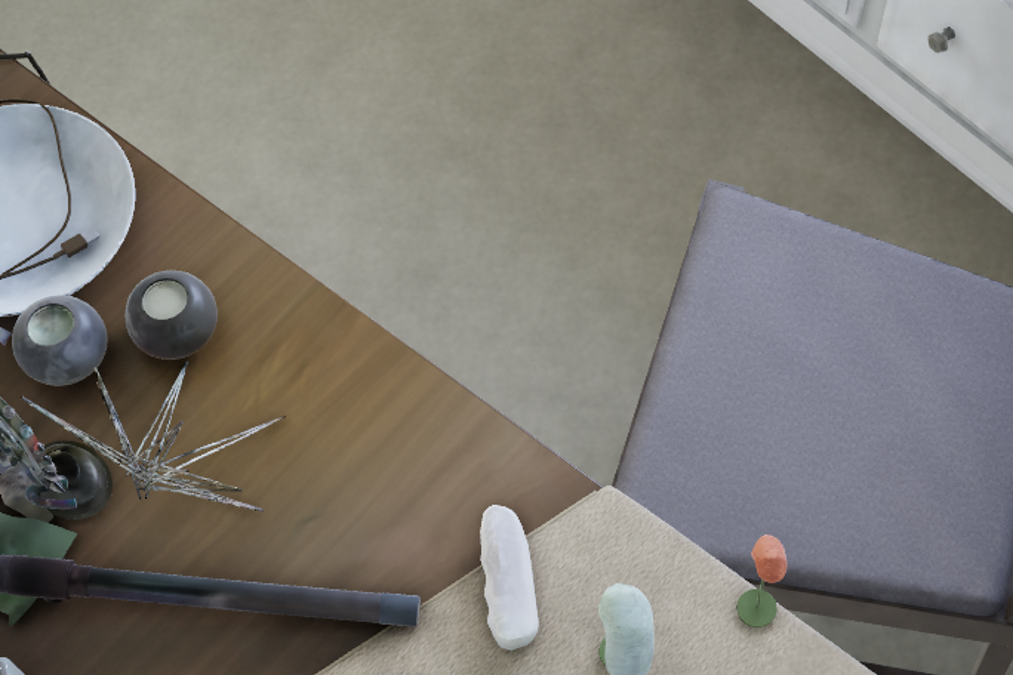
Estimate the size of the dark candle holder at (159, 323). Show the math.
Actual size ≈ 7.5 cm
Opposite edges: (126, 315), (217, 315)
Size in the image = 217 - 126 = 91 px
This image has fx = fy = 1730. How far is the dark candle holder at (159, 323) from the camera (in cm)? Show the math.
Distance from the camera = focal length × actual size / size in the image = 1730 × 7.5 / 91 = 142.6 cm
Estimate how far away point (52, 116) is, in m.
1.56
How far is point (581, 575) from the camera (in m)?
1.39
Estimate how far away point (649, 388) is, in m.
1.84
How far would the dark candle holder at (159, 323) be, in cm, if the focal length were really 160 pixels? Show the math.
Distance from the camera = focal length × actual size / size in the image = 160 × 7.5 / 91 = 13.2 cm
